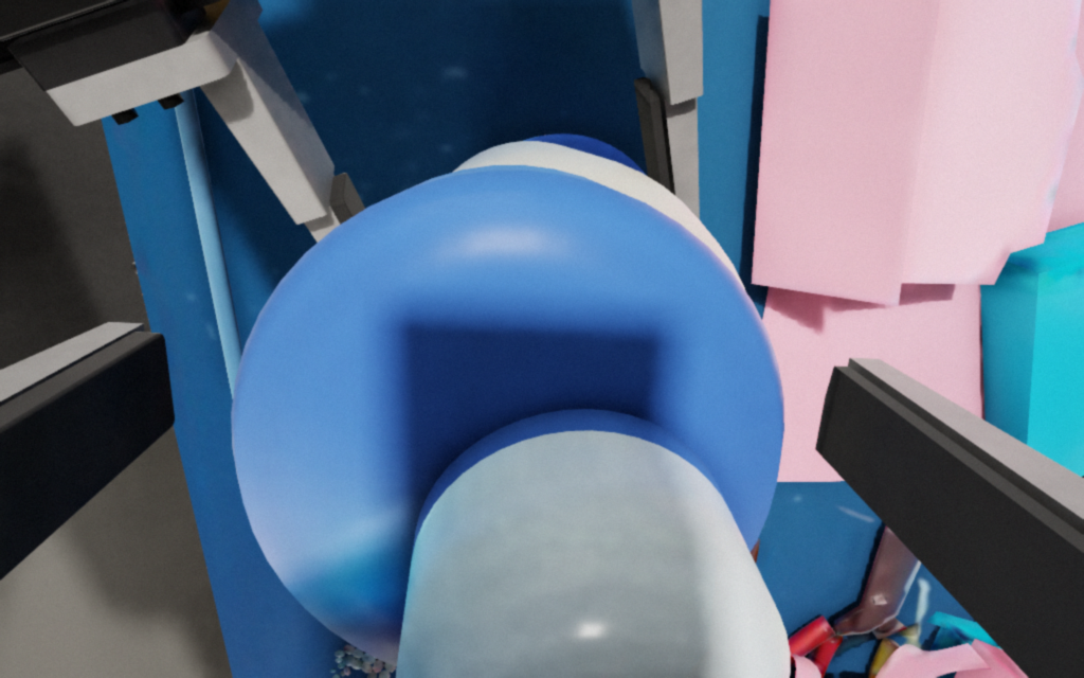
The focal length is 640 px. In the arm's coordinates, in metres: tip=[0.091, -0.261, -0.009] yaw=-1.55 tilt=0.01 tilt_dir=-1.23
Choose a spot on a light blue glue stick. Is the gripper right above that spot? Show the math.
Light blue glue stick: pixel (231, 345)
Spot straight below the gripper: (506, 378)
Gap right in the image ≈ -0.108 m
Gap up in the image ≈ -0.061 m, after correcting for the viewing angle (in raw pixels, the point is above the landing spot)
Image right, in the arm's axes = (cos(yaw), sin(yaw)) = (cos(-1.55), sin(-1.55)) = (0.021, -1.000)
Image up, in the arm's axes = (-sin(yaw), cos(yaw)) = (1.000, 0.021)
Move = gap right × image right + gap up × image up = -0.108 × (0.021, -1.000) + (-0.061) × (1.000, 0.021) = (-0.063, 0.107) m
Goal = tip + move = (0.091, -0.261) + (-0.063, 0.107) = (0.028, -0.154) m
Distance to move = √((-0.063)² + 0.107²) = 0.124 m
Lined up (within 0.02 m)? 0.124 ≥ 0.02, so no
